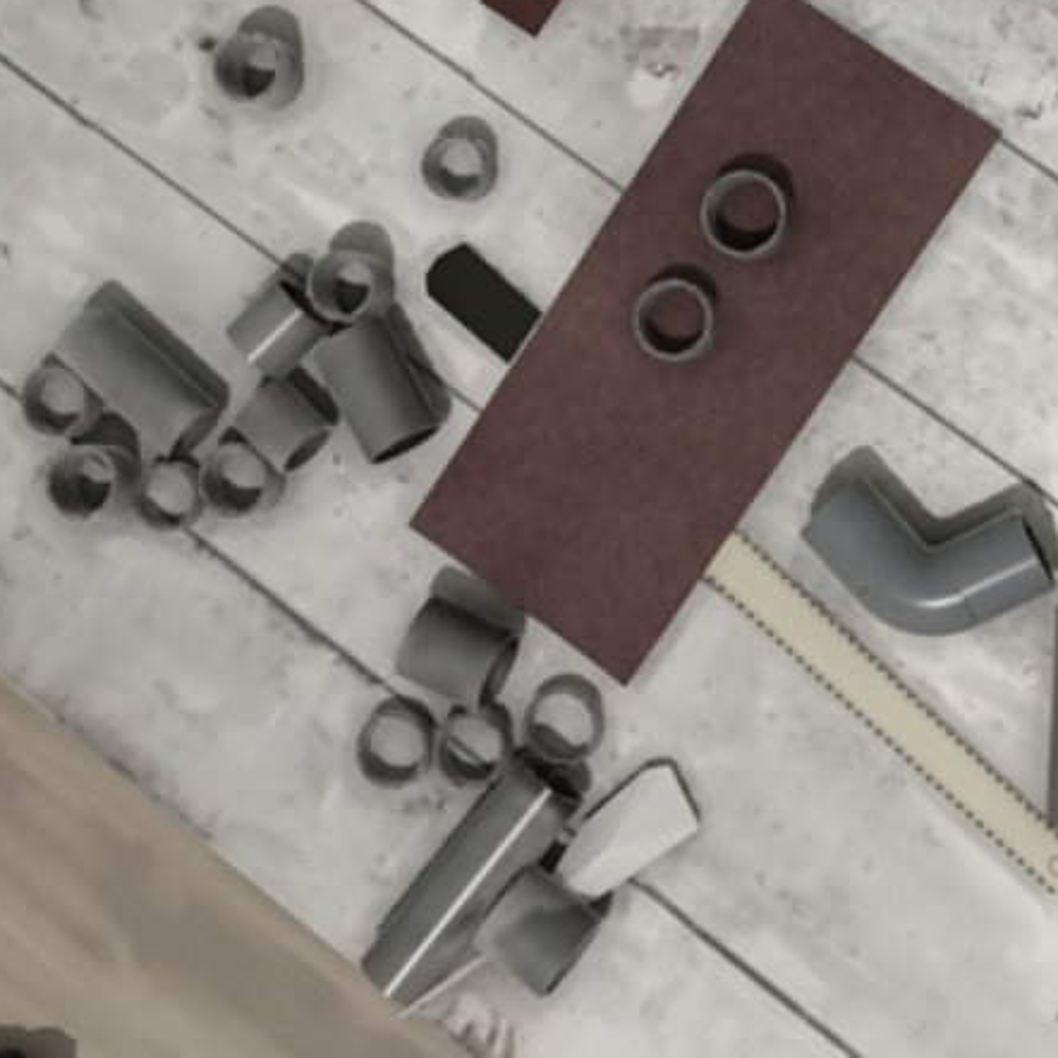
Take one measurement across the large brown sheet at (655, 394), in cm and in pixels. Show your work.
True size ≈ 22.9 cm
Edges: (516, 605), (884, 52)
Size in the image = √((884 - 516)² + (605 - 52)²) = 664 px
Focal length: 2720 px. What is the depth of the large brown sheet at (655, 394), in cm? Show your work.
Distance = focal length · true size / size in the image = 2720 · 22.9 / 664 = 93.8 cm
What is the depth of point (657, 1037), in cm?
91.7
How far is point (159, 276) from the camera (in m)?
0.97
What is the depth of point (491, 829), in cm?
90.6
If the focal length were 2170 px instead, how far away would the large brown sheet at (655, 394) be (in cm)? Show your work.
Distance = focal length · true size / size in the image = 2170 · 22.9 / 664 = 74.8 cm
